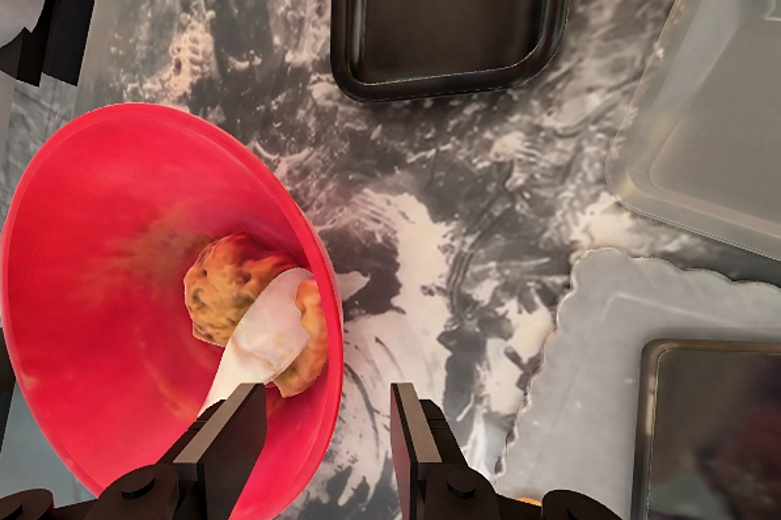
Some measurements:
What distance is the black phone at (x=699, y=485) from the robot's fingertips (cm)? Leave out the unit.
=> 22.4
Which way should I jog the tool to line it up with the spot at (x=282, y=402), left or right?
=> left
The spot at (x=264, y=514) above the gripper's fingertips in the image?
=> no
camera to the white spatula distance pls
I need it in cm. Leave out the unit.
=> 19.8
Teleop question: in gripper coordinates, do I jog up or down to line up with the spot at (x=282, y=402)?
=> down
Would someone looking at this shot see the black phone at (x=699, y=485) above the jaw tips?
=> no
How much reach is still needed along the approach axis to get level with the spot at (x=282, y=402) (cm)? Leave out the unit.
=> 13.5
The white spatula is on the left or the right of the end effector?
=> left
